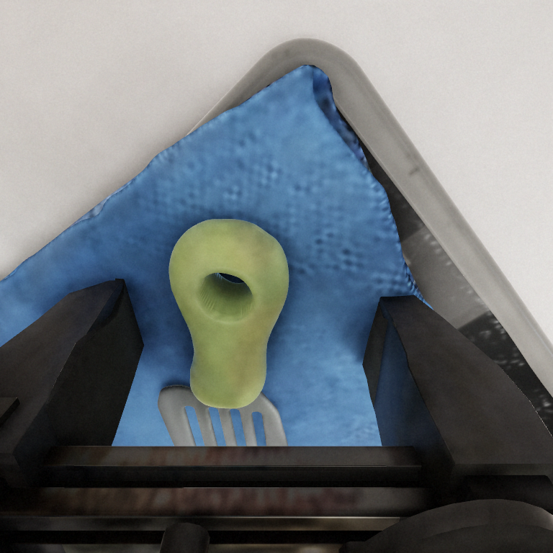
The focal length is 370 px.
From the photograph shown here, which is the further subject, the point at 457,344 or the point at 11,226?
the point at 11,226

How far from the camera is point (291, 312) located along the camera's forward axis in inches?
3.35

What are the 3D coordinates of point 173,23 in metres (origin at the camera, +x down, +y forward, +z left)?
(-0.048, 0.071, 0.020)

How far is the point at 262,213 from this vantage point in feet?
0.26

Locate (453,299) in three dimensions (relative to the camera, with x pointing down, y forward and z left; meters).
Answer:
(0.006, 0.094, -0.045)

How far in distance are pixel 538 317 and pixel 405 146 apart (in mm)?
63

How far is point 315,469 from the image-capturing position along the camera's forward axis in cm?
5.3

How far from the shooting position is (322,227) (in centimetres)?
7.7

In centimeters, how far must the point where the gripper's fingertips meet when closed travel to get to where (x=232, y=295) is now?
1.5

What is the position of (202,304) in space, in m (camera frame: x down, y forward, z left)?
(0.005, 0.071, 0.014)

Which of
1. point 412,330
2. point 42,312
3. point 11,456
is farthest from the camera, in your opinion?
point 42,312

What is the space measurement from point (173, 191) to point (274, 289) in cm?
2.9

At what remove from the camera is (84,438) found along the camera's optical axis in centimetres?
6.3

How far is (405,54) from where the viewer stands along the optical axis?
73 mm

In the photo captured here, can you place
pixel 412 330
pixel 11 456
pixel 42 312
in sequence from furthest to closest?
pixel 42 312
pixel 412 330
pixel 11 456

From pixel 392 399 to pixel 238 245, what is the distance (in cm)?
4.0

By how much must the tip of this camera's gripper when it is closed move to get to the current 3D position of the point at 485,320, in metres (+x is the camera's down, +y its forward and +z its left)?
(0.000, 0.005, -0.061)

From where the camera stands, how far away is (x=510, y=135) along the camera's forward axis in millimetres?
79

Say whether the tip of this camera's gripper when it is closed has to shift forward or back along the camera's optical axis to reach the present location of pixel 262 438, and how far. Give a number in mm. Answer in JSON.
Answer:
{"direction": "forward", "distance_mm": 20}

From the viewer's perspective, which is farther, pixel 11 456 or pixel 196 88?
pixel 196 88

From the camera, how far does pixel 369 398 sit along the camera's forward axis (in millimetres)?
102

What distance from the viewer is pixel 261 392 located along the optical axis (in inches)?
3.83

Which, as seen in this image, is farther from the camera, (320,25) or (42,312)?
(42,312)

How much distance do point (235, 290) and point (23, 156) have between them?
56mm

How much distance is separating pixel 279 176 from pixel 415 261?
40 millimetres

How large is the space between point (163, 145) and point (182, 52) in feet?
0.06

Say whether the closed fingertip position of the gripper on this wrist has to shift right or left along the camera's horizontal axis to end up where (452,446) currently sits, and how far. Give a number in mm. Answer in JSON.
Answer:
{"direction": "right", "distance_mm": 28}
